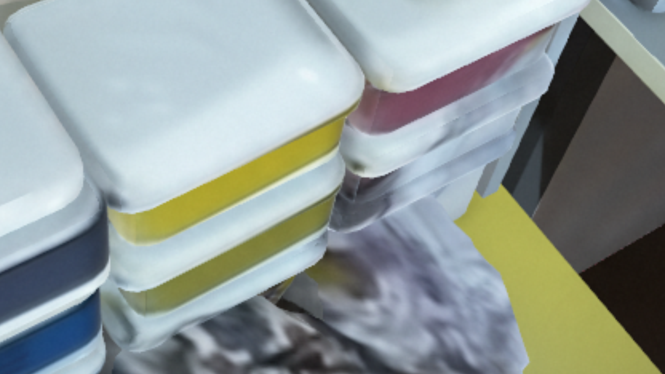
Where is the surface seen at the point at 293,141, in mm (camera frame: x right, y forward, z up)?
(-15, 458, 18)

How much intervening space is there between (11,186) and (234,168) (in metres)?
0.087

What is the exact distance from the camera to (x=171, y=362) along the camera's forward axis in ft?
1.741

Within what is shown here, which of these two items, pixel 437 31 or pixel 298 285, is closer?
pixel 437 31

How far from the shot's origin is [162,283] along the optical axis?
0.501 m

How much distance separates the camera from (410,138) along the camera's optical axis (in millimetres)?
533

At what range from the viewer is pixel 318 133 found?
485 millimetres

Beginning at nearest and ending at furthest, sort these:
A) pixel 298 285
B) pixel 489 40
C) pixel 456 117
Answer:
1. pixel 489 40
2. pixel 456 117
3. pixel 298 285

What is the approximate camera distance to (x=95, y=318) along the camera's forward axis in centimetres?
49.0

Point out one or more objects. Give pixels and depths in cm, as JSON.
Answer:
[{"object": "container", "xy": [457, 190], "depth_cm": 64.5}]

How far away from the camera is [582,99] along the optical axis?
746 millimetres

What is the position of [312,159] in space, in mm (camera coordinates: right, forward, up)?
(-9, 500, 12)

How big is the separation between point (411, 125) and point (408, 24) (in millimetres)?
65

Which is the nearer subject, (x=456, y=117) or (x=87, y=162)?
(x=87, y=162)

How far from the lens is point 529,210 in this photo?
2.820ft

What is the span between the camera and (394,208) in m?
0.584

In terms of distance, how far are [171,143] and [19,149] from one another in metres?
0.057
